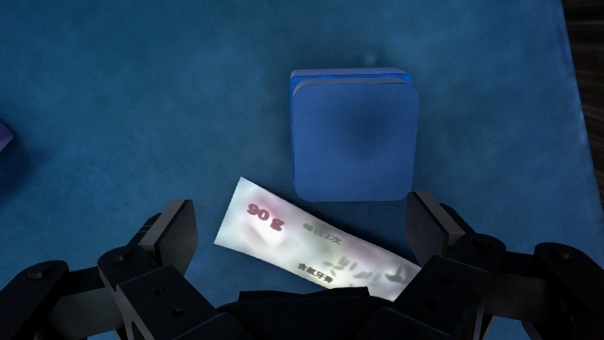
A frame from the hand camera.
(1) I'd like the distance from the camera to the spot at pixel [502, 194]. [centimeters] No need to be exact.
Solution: 25 centimeters
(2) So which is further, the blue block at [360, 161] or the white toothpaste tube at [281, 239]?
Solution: the white toothpaste tube
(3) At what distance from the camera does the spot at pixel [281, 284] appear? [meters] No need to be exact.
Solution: 0.27 meters
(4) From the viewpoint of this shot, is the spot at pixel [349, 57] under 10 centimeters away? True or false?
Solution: false
